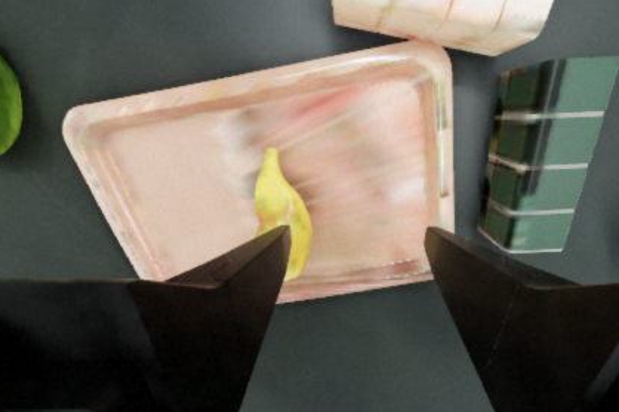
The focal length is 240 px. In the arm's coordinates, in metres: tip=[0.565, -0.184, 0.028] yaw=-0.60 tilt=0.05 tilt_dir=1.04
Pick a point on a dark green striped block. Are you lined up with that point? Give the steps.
Dark green striped block: pixel (538, 129)
Spot straight below the gripper: (353, 199)
Gap right in the image ≈ 0.086 m
Gap up in the image ≈ 0.047 m
Image right, in the arm's axes = (cos(yaw), sin(yaw)) = (cos(-0.60), sin(-0.60)) = (0.825, -0.565)
Image up, in the arm's axes = (-sin(yaw), cos(yaw)) = (0.565, 0.825)
Move = gap right * image right + gap up * image up = 0.086 * (0.825, -0.565) + 0.047 * (0.565, 0.825) = (0.098, -0.010) m
New position = tip + move = (0.565, -0.184) + (0.098, -0.010) = (0.663, -0.194) m
Length of the move = sqrt(0.098^2 + (-0.010)^2) = 0.099 m
Lined up (within 0.02 m)? 0.099 >= 0.02, so no
